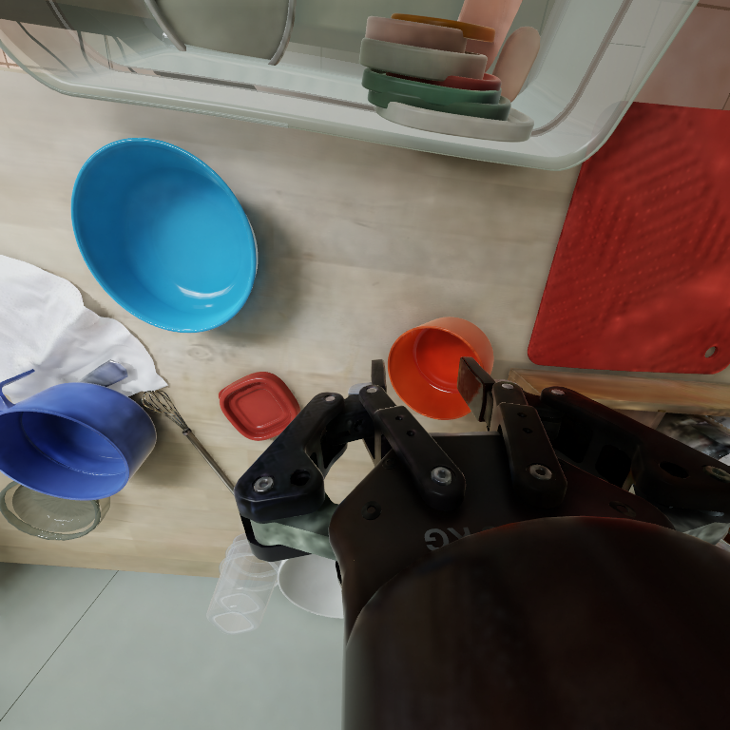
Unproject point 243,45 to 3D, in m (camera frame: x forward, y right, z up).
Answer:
(0.210, -0.093, 0.246)

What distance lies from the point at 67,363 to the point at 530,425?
0.366 m

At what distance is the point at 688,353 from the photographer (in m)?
0.246

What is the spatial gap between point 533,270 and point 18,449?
475 mm

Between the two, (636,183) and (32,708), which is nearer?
(636,183)

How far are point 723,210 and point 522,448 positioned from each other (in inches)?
11.28

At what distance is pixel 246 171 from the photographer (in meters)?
0.197

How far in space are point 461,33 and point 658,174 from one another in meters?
0.165

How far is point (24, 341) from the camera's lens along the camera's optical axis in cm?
23.8

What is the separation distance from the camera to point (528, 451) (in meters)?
0.078

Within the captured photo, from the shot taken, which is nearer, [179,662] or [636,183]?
[636,183]

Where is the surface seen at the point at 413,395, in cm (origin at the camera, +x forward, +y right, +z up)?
(22.8, 4.1, -2.6)

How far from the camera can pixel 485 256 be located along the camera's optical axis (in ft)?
0.717

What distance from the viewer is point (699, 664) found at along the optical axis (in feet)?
0.080

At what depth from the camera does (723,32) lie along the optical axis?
80.7cm

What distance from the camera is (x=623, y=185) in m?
0.196

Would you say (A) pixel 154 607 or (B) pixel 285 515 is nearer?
(B) pixel 285 515
